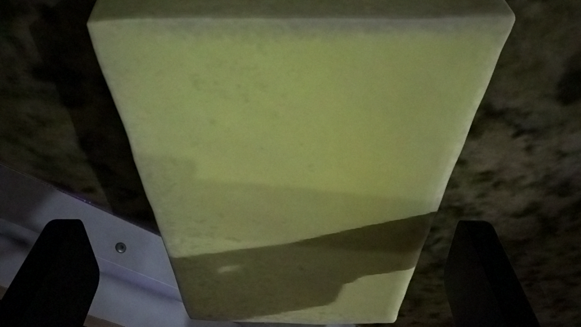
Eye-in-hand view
(1) How far back from the lens is the surface at (70, 169)? Answer in a sentence.
Solution: The surface at (70, 169) sits about 13.4cm away.
(2) How far back from the lens is the surface at (26, 74)? Answer in a sentence.
Solution: The surface at (26, 74) sits about 10.9cm away.
(3) How far back from the lens is the surface at (195, 153)? Answer in a sentence.
Solution: The surface at (195, 153) sits about 9.7cm away.
(4) How far back from the lens is the surface at (219, 179)? Answer in a sentence.
Solution: The surface at (219, 179) sits about 10.3cm away.
(5) How far back from the lens is the surface at (438, 92)? Answer in a sentence.
Solution: The surface at (438, 92) sits about 8.4cm away.
